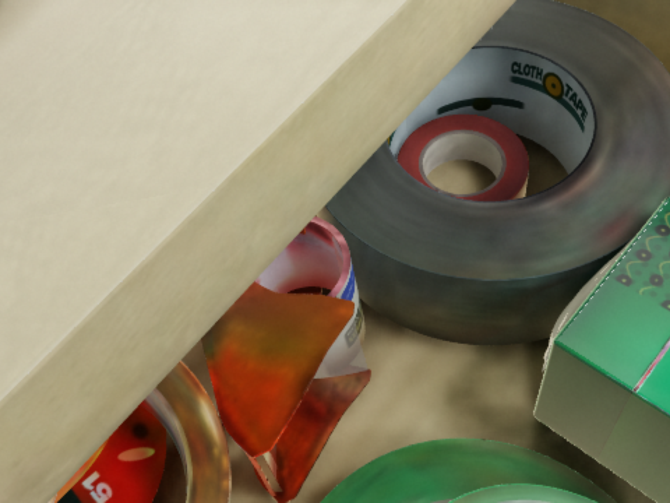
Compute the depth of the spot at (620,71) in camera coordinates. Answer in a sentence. Measured from the camera, the spot at (620,71) is 29.6 cm away.
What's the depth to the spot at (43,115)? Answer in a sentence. From where the picture was taken, the spot at (43,115) is about 16.6 cm away.
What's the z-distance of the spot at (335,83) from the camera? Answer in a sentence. The image puts the spot at (335,83) at a depth of 16.5 cm.
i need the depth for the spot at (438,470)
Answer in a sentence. From where the picture was taken, the spot at (438,470) is about 24.5 cm away.
